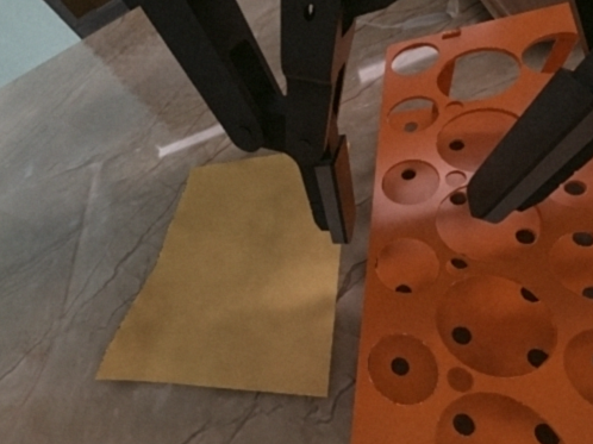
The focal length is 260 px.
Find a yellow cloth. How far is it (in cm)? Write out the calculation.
Pixel: (257, 229)
Edge pixels: (212, 386), (229, 160)
Size in the image = √((229 - 212)² + (386 - 160)²) = 227 px
Real size ≈ 17.1 cm
Distance from the camera = focal length · real size / size in the image = 260 · 17.1 / 227 = 19.6 cm
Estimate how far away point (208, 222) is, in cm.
20.5
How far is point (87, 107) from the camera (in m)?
0.356
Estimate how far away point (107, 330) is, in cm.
20.2
